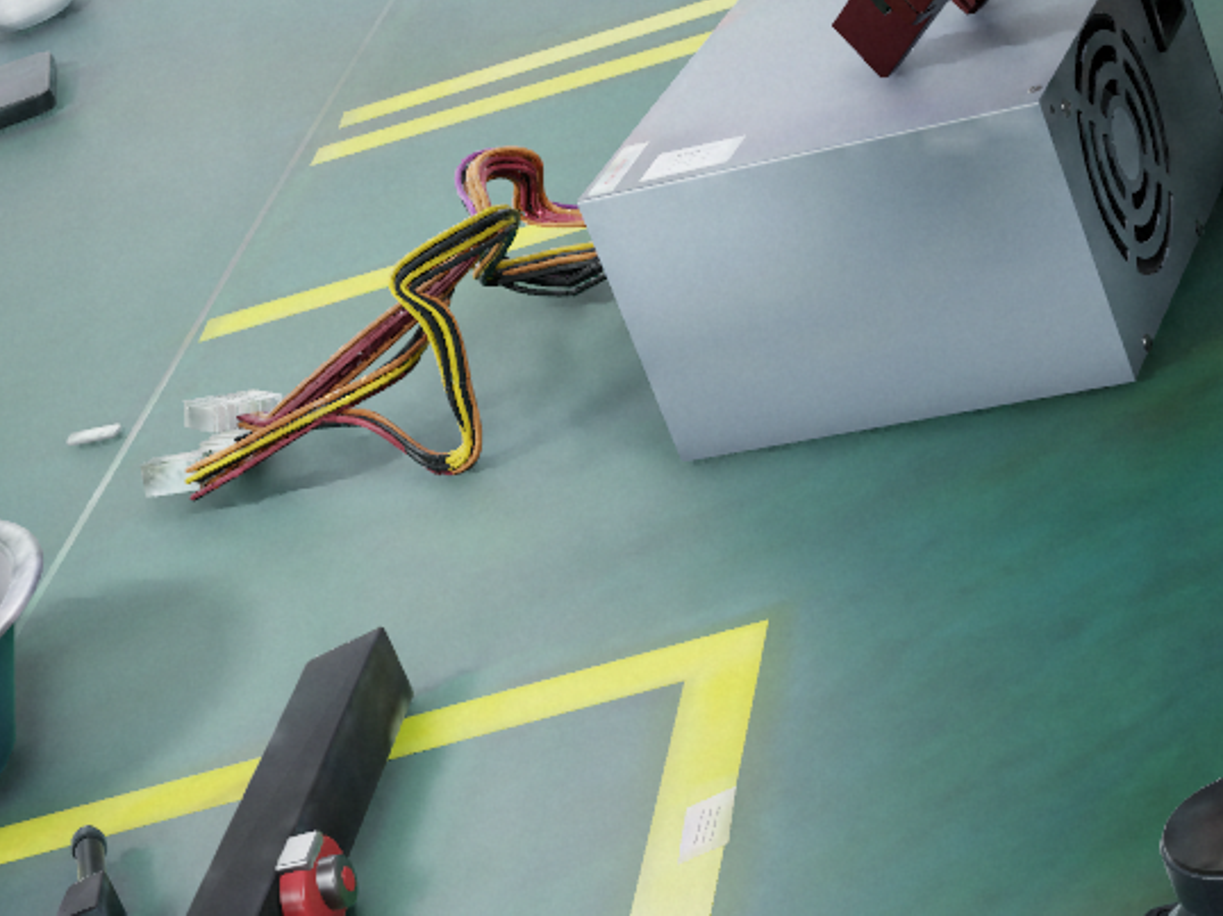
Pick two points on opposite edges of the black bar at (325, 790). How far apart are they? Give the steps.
Real span ≈ 3.0 cm
Endpoints: (259, 759), (368, 811)
Span in pixels = √((368 - 259)² + (811 - 759)²) = 121 px
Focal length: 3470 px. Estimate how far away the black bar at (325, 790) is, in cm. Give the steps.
Depth = focal length · real span / span in pixels = 3470 · 3.0 / 121 = 86.0 cm
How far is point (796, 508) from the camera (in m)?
0.956
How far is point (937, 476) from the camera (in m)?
0.942
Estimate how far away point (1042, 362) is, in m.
0.956
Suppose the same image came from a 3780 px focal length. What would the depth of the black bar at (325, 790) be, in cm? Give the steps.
Depth = focal length · real span / span in pixels = 3780 · 3.0 / 121 = 93.7 cm
